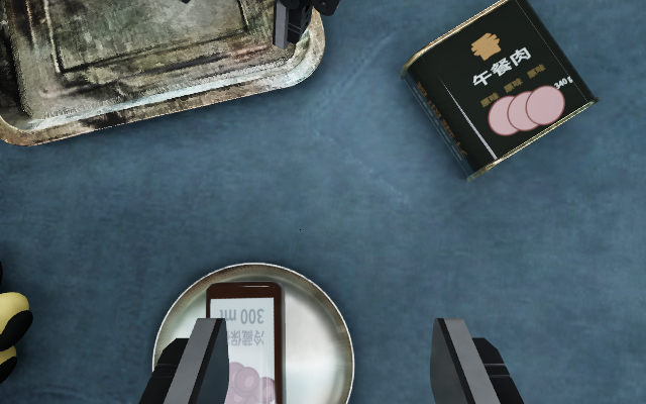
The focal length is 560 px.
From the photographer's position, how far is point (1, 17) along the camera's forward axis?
429 millimetres

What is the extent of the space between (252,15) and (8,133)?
0.651ft

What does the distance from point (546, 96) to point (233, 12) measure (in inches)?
9.26

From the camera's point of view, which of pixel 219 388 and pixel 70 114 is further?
pixel 70 114

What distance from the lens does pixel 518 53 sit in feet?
1.203

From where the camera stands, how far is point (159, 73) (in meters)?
0.424

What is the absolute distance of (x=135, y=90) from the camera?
1.389 feet

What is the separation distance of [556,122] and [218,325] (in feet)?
0.959

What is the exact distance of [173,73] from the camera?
424mm

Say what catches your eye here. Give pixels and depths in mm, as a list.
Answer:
- black luncheon meat can (478, 94): 364 mm

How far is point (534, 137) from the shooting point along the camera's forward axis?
1.176 ft

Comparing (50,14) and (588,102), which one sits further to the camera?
(50,14)

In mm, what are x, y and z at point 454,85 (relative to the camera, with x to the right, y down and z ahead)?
(86, -76, 366)

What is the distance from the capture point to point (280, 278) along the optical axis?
40.2 cm

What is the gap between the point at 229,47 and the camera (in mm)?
425

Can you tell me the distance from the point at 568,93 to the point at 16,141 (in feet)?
1.259

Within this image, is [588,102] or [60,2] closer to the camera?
[588,102]

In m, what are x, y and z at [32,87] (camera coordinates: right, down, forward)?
(-0.220, -0.087, 0.426)
